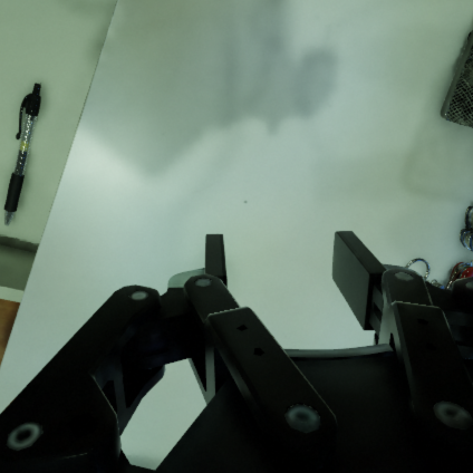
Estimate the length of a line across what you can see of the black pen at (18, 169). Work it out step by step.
Real span ≈ 13.9 cm
Edge pixels: (9, 224), (35, 83)
Span in the image = √((35 − 9)² + (224 − 83)²) = 143 px
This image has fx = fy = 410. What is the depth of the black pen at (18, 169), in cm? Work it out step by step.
Depth = focal length × real span ÷ span in the image = 410 × 13.9 ÷ 143 = 39.9 cm
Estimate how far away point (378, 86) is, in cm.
30.0
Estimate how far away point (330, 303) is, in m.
0.358
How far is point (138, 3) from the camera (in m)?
0.251
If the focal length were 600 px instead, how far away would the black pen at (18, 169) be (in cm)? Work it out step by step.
Depth = focal length × real span ÷ span in the image = 600 × 13.9 ÷ 143 = 58.3 cm
